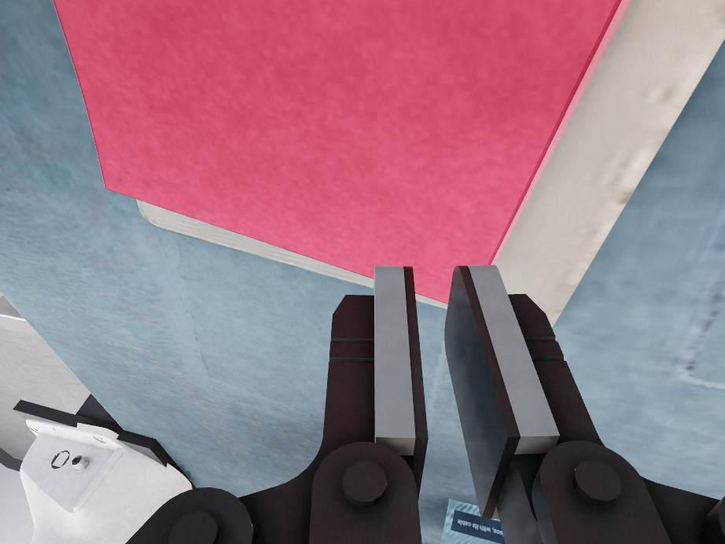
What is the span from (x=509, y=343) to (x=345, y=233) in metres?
0.136

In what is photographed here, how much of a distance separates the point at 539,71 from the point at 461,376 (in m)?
0.092

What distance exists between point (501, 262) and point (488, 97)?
3.60 inches

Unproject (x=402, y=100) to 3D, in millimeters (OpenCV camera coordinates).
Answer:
(12, -51, 162)

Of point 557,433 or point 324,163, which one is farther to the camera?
point 324,163

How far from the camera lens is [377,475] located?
2.42 inches

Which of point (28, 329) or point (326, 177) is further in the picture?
point (28, 329)

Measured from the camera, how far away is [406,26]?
0.146m

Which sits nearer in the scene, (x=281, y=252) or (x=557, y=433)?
(x=557, y=433)

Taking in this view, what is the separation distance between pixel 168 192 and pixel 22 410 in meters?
0.575

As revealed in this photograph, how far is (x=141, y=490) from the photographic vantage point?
1.994 feet

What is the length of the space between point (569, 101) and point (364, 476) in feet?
0.406

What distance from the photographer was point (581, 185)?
19.3cm

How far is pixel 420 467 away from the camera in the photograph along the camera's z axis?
73 mm

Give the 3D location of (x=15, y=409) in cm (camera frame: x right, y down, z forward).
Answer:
(-42.3, 16.8, 65.1)

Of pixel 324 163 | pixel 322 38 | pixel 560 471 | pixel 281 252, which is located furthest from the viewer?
pixel 281 252

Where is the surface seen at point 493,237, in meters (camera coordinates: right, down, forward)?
(0.046, -0.012, 0.190)

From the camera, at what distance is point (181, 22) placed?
16.6cm

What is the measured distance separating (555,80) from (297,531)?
0.129m

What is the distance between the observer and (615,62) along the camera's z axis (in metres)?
0.160

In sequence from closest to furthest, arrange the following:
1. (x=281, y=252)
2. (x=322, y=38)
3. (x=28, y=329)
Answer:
(x=322, y=38) < (x=281, y=252) < (x=28, y=329)

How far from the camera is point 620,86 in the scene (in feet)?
0.540

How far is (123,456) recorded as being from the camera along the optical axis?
0.608m
